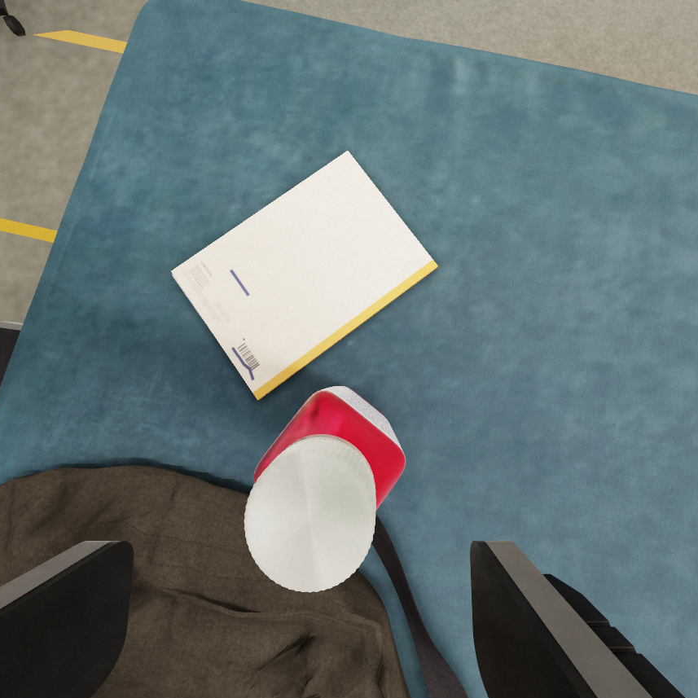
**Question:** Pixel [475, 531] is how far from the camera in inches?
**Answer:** 10.3

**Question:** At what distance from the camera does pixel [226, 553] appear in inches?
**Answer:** 9.7

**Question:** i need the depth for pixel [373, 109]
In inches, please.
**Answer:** 12.1

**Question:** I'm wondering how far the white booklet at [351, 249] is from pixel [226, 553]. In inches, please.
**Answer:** 10.6

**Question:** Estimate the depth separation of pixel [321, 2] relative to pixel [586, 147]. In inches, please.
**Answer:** 36.4

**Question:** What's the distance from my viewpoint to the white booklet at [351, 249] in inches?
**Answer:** 11.4

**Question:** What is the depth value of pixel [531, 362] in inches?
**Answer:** 10.7

